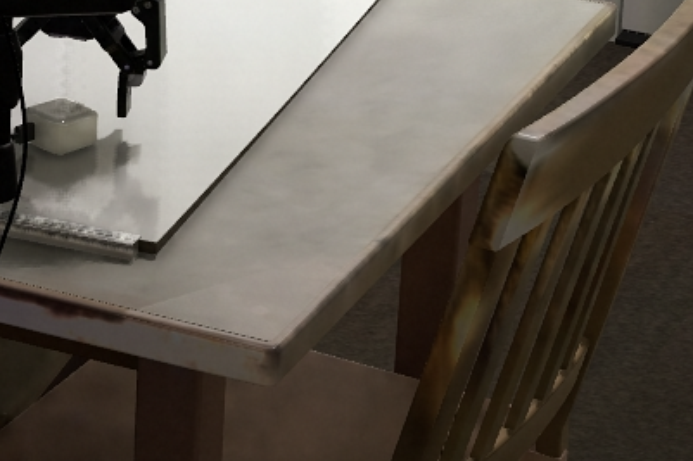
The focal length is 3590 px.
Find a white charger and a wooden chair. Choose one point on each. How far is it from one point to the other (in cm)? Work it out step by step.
White charger: at (61, 137), depth ≈ 274.7 cm
Wooden chair: at (536, 159), depth ≈ 252.1 cm
Gap in the image plane ≈ 35.2 cm
Depth gap = 274.7 - 252.1 = 22.6 cm
Straight-line distance = √(gap in the image plane² + depth gap²) = √(35.2² + 22.6²) = 41.8 cm
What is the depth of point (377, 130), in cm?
285.5
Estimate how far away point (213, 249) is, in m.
2.634
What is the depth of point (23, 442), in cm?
297.9
